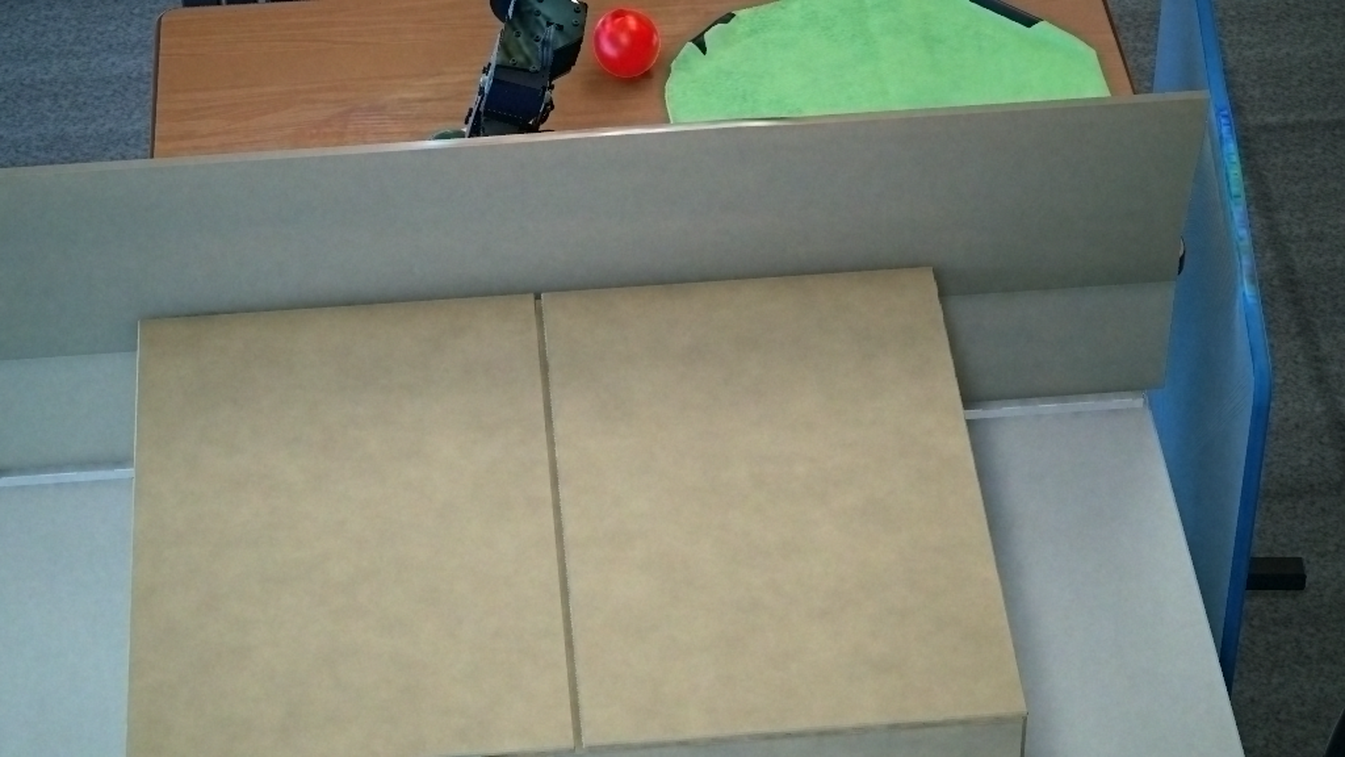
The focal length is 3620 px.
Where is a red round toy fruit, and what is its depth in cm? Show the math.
Pixel: (632, 45)
Edge pixels: (627, 9), (627, 77)
Apparent size = 77 − 9 = 68 px
Actual size ≈ 4.6 cm
Distance from the camera = focal length × actual size / apparent size = 3620 × 4.6 / 68 = 244.9 cm
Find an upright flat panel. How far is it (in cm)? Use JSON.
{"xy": [1077, 196], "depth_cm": 225.0}
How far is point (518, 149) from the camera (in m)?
2.172
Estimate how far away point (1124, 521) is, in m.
2.312
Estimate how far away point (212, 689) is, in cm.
203.0
